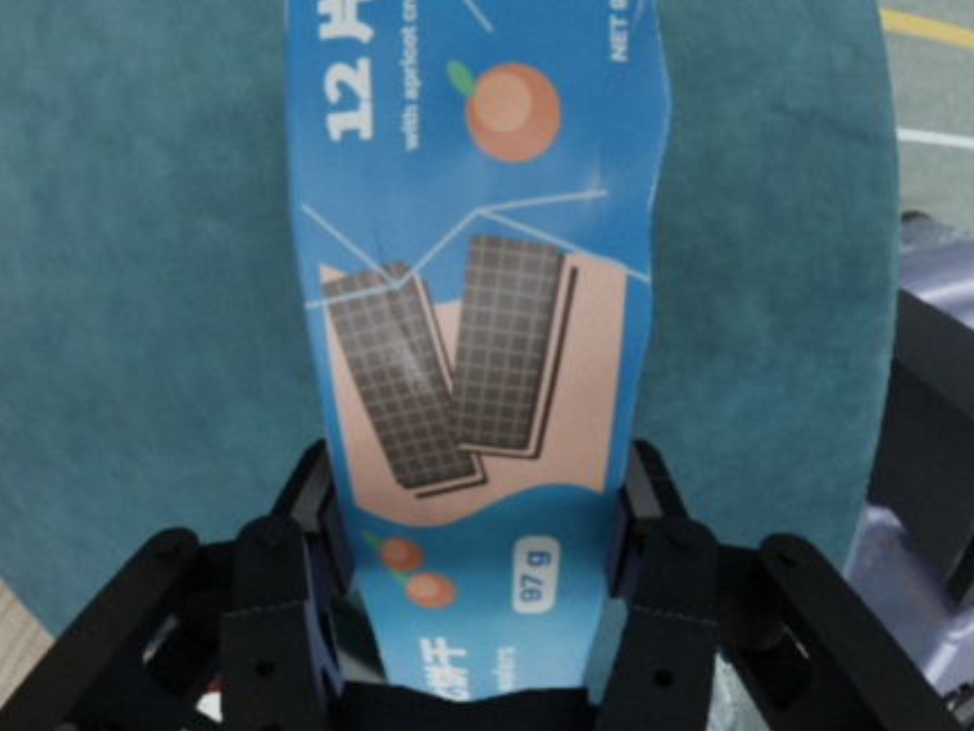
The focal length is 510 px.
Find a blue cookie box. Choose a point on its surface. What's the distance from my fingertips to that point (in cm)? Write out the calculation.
Where the fingertips would meet: at (481, 460), depth ≈ 11.8 cm
Blue cookie box: at (500, 55), depth ≈ 5.9 cm
Forward = object depth - fingertip depth = 5.9 - 11.8 = -5.9 cm
Right of the fingertips ≈ 0.5 cm
Down from the fingertips ≈ -6.2 cm
Total distance = sqrt(forward^2 + right^2 + down^2) = sqrt((-5.9)^2 + 0.5^2 + (-6.2)^2) = 8.6 cm
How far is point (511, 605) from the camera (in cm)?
10.5
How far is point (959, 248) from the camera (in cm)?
52.5
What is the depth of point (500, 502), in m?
0.09
